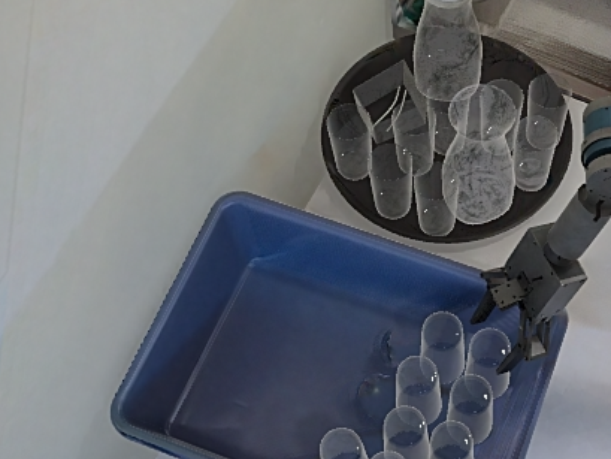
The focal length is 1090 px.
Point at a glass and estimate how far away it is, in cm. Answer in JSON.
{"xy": [528, 162], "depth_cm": 157.7}
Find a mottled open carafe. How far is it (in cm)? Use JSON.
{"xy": [480, 172], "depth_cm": 151.8}
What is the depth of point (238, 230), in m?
1.539
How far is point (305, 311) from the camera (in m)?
1.570
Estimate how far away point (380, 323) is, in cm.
156.4
